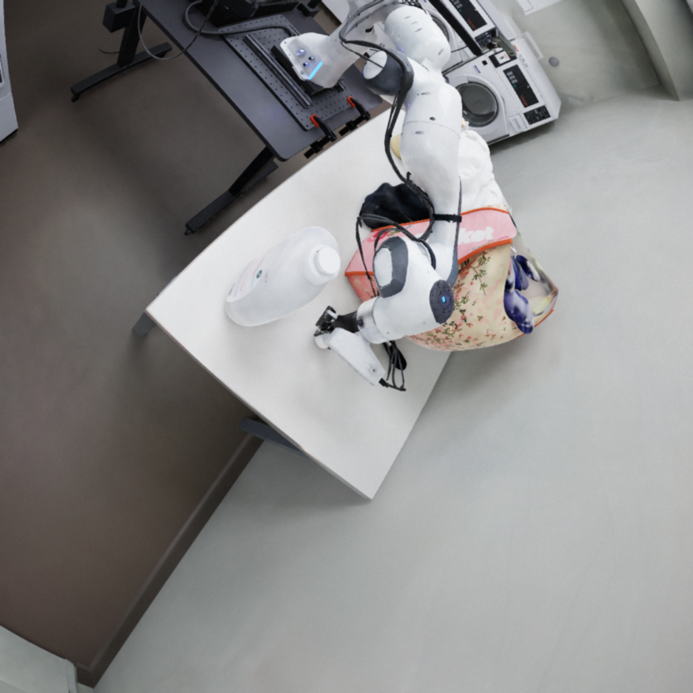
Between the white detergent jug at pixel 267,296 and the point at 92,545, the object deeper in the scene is the point at 92,545.
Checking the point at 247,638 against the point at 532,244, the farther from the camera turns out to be the point at 532,244.
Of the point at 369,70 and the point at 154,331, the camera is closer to the point at 369,70.
